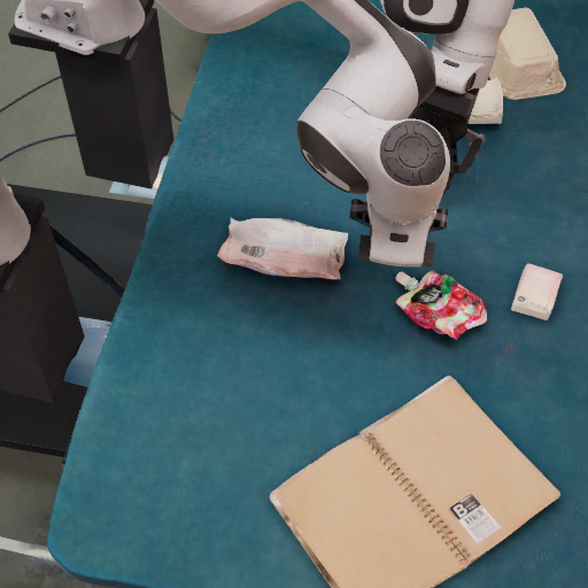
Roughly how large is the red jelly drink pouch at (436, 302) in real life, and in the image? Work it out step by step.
True span: about 11.6 cm
Edge pixels: (406, 280), (471, 327)
Span in pixels = sqrt((471 - 406)^2 + (327 - 280)^2) = 80 px
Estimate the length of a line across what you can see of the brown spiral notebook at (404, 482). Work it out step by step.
True span: about 21.3 cm
Edge pixels: (366, 427), (465, 568)
Span in pixels = sqrt((465 - 366)^2 + (568 - 427)^2) = 172 px
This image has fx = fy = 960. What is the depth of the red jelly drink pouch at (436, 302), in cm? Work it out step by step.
Distance from the camera = focal length * true span / span in pixels = 960 * 11.6 / 80 = 139.2 cm
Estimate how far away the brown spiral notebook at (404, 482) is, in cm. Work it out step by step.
Distance from the camera = focal length * true span / span in pixels = 960 * 21.3 / 172 = 118.9 cm
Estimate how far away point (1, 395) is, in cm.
189.0
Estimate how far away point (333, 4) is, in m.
1.00
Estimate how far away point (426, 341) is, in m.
1.33
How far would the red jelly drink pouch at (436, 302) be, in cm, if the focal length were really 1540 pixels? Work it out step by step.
Distance from the camera = focal length * true span / span in pixels = 1540 * 11.6 / 80 = 223.3 cm
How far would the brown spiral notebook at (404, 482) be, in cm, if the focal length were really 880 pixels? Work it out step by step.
Distance from the camera = focal length * true span / span in pixels = 880 * 21.3 / 172 = 109.0 cm
